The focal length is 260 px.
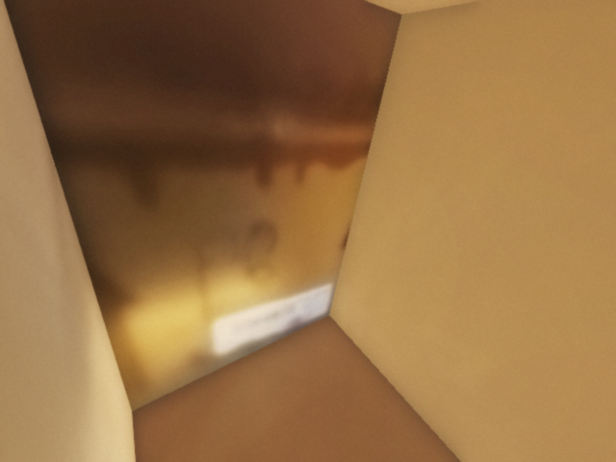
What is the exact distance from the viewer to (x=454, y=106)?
0.132m

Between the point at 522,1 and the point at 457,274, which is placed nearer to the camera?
the point at 522,1

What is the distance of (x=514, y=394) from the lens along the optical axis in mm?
130

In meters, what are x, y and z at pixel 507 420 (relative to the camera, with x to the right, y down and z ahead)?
(0.105, 0.099, 0.135)

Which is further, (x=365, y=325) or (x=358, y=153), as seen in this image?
(x=365, y=325)

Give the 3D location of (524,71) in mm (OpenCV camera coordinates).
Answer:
(91, -67, 108)

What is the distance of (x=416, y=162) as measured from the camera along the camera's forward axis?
15.5 centimetres

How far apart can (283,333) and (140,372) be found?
0.106 metres

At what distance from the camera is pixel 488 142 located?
12.3cm

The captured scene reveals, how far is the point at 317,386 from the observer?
194mm

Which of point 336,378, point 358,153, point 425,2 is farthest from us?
point 336,378

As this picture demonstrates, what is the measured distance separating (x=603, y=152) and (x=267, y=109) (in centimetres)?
13.8

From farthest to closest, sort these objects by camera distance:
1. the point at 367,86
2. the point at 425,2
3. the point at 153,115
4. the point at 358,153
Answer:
the point at 358,153 > the point at 367,86 > the point at 425,2 > the point at 153,115

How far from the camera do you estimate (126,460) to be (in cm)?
12.4

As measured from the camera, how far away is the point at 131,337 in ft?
0.476

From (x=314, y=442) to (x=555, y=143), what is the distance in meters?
0.204

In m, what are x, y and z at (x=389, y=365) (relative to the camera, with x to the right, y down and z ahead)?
(0.063, 0.104, 0.199)

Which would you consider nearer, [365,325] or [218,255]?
[218,255]

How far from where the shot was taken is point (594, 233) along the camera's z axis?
0.324 ft

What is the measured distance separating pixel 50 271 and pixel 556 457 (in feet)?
0.707

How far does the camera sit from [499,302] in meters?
0.130

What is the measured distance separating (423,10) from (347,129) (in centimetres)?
7.0

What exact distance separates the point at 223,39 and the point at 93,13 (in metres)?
0.043
